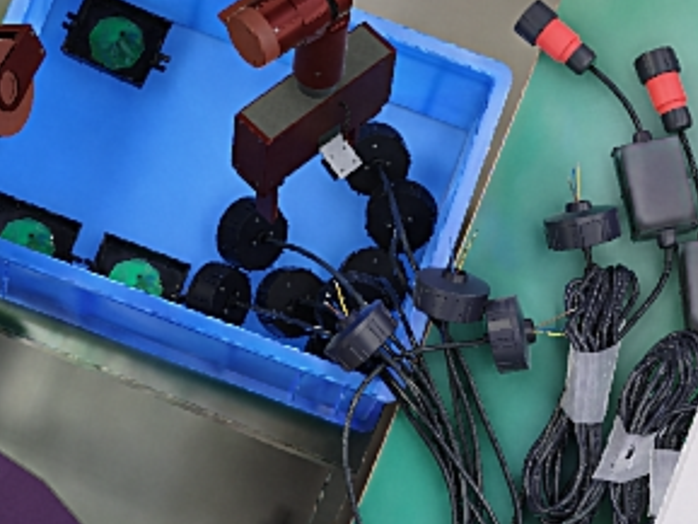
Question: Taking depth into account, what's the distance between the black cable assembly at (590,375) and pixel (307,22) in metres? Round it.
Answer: around 0.5 m

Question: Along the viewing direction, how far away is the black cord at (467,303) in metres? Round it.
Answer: around 3.8 m

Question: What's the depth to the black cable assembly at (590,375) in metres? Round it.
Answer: around 3.8 m

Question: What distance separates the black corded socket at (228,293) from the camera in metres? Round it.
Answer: around 4.0 m

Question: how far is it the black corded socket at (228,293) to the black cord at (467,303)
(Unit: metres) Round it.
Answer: around 0.3 m

